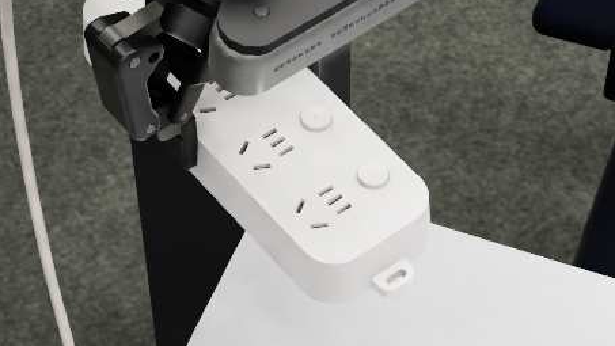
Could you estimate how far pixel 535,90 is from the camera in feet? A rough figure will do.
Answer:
7 ft.
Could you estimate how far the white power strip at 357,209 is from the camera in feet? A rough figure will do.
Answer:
3 ft.
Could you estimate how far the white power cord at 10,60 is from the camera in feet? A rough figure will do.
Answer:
4 ft.
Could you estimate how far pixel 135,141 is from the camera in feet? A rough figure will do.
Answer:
5 ft.
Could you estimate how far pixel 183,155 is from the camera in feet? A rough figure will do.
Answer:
3 ft.
